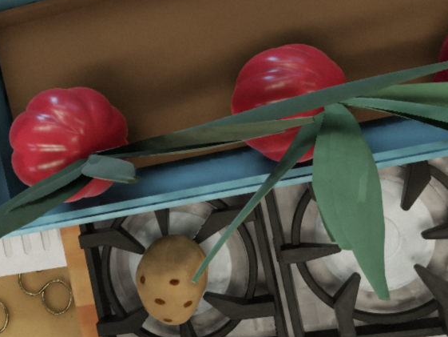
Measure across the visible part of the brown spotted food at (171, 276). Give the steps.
Real span ≈ 5.5 cm
Edge pixels: (152, 316), (190, 239)
Span in the image = sqrt((190 - 152)^2 + (316 - 239)^2) = 86 px
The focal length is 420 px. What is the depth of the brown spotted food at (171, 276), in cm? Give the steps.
Depth = focal length * real span / span in the image = 420 * 5.5 / 86 = 26.9 cm
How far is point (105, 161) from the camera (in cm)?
12.2
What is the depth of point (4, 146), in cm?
17.9
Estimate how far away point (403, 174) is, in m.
0.288
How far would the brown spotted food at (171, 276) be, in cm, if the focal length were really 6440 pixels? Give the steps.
Depth = focal length * real span / span in the image = 6440 * 5.5 / 86 = 411.9 cm
